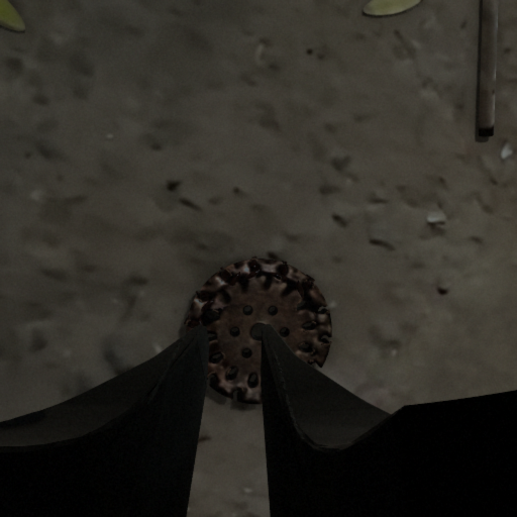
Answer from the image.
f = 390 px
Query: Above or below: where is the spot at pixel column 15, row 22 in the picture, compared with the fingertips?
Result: Above.
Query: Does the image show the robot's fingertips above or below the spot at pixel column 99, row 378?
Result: Above.
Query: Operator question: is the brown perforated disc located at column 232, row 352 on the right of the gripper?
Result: No.
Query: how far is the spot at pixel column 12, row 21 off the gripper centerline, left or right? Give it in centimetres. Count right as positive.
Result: -18.5
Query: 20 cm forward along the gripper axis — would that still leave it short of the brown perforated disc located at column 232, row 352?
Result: No.
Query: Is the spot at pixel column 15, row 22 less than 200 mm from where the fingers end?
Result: No.
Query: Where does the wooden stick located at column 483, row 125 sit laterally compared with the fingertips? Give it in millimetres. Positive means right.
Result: 201
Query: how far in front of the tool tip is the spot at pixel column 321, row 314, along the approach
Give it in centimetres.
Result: 12.6
